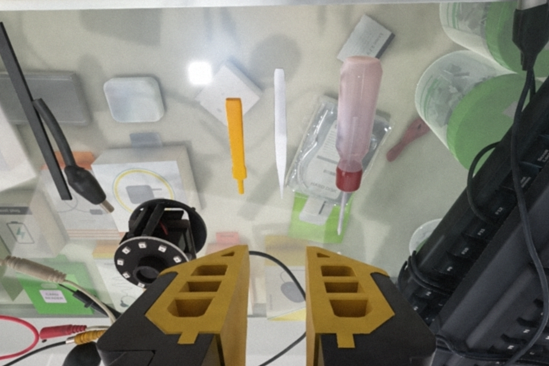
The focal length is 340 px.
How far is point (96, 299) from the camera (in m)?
0.29
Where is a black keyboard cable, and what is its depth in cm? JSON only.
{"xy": [526, 90], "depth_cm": 18.5}
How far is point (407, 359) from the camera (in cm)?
7.0
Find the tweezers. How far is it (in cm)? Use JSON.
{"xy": [279, 78], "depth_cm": 19.4}
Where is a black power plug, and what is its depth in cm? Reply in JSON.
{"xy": [91, 190], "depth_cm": 22.5}
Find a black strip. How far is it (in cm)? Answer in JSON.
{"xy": [47, 149], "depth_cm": 22.0}
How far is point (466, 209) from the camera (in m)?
0.22
